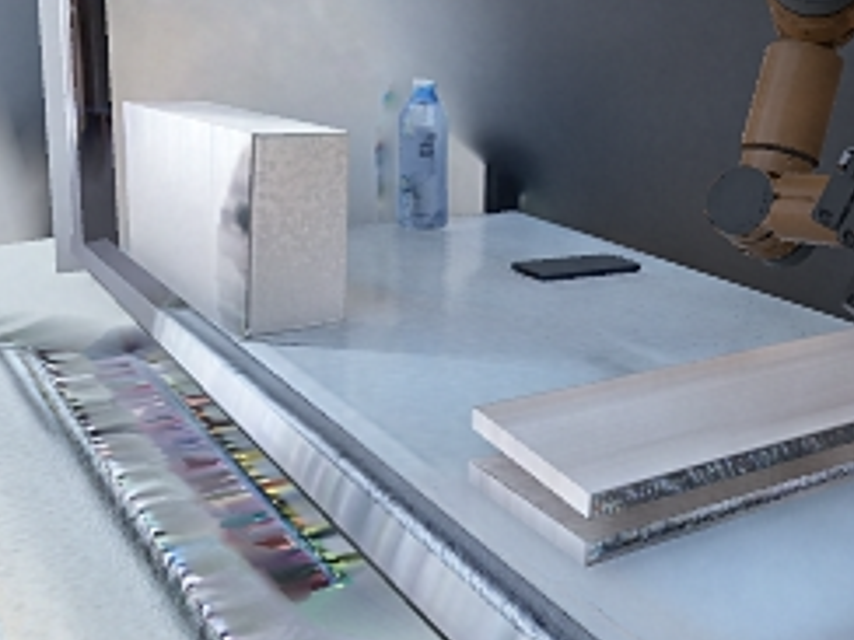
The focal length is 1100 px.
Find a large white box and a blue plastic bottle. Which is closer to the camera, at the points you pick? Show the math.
Large white box: pixel (257, 225), depth ≈ 120.0 cm
Blue plastic bottle: pixel (414, 169), depth ≈ 178.3 cm
Depths: 120.0 < 178.3
Answer: large white box
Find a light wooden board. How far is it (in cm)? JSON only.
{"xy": [568, 477], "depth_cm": 77.9}
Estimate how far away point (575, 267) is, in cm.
155.8
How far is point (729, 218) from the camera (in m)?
1.405
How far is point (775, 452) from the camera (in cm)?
85.3
